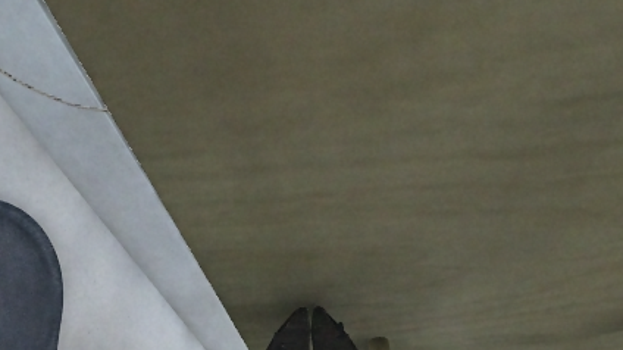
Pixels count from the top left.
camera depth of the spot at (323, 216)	104 millimetres
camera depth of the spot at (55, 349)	462 millimetres
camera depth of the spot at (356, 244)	112 millimetres
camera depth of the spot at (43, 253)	479 millimetres
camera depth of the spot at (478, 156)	93 millimetres
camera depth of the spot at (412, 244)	114 millimetres
